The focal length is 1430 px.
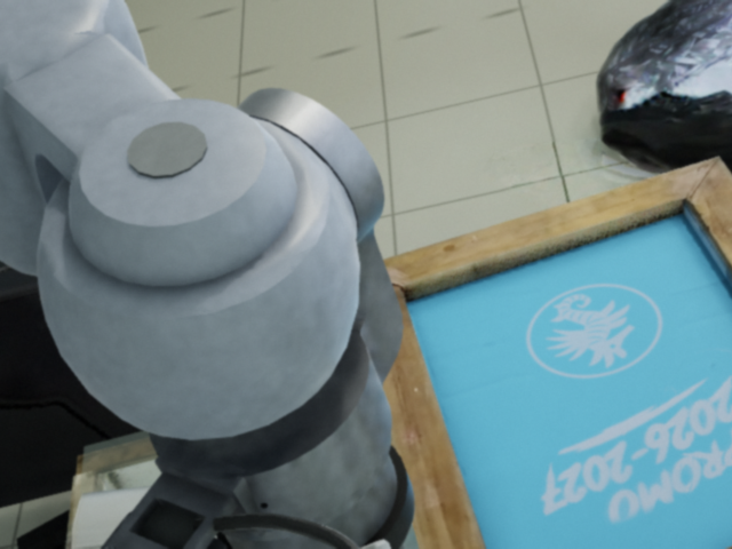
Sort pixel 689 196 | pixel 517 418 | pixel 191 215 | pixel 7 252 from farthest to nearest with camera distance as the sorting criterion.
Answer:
pixel 689 196
pixel 517 418
pixel 7 252
pixel 191 215

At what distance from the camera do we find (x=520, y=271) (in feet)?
3.48

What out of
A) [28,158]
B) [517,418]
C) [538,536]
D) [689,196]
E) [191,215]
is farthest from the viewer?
[689,196]

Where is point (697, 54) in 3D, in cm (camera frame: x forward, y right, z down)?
(235.8, 54.7, -36.4)

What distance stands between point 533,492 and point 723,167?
322 millimetres

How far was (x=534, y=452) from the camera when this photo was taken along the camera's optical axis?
92.2 centimetres

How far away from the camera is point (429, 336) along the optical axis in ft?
3.39

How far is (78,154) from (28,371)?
120.0cm

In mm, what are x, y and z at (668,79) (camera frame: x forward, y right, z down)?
(2369, 502, -323)

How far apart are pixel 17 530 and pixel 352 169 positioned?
184.9 centimetres

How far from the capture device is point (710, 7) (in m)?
2.41

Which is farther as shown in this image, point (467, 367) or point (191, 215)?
point (467, 367)

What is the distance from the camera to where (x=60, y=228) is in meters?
0.41

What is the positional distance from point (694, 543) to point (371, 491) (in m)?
0.42

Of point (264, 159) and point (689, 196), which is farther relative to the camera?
point (689, 196)

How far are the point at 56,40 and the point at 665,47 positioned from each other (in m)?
2.08

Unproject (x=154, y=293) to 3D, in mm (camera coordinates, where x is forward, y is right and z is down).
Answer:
(386, -57, 5)

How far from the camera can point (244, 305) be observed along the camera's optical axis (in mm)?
385

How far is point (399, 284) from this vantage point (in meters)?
1.06

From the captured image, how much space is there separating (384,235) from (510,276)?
4.705ft

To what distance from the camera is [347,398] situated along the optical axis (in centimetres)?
44.5

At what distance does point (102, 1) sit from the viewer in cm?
45.1

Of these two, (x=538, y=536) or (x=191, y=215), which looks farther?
(x=538, y=536)
